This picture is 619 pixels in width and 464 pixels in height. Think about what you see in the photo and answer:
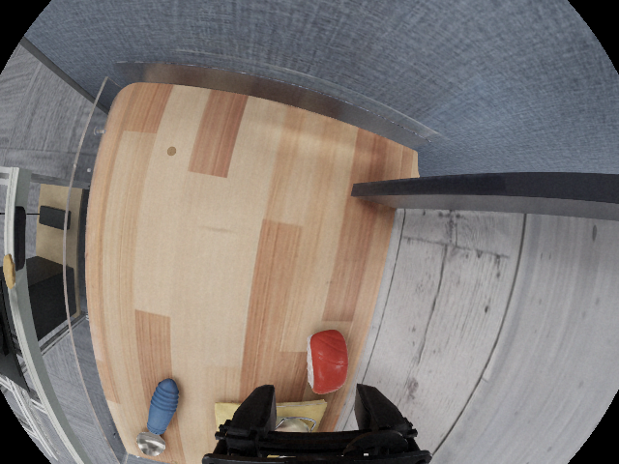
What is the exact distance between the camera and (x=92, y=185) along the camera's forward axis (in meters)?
0.125

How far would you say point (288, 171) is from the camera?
16.9 cm

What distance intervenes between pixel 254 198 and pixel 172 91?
107mm

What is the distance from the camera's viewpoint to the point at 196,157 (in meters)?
0.149

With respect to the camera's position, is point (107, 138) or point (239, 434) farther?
point (107, 138)

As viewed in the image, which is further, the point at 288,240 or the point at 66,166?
the point at 66,166

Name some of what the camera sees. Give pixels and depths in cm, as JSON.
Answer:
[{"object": "blue handled spoon", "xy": [160, 400], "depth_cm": 13.6}]

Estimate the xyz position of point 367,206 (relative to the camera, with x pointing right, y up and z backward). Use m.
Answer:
(0.047, 0.021, -0.190)

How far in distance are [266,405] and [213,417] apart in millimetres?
125

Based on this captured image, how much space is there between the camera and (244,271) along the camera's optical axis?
16.6 cm

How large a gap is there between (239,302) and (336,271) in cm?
7.8

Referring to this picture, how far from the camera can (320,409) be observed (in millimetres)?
187

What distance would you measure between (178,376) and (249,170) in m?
0.179

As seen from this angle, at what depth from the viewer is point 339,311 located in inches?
7.53

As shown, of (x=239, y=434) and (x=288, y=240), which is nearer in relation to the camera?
(x=239, y=434)

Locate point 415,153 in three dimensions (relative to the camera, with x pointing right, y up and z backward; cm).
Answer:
(9.9, 7.4, -20.1)

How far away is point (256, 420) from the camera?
0.289 feet

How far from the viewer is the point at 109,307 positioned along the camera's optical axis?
13.5 centimetres
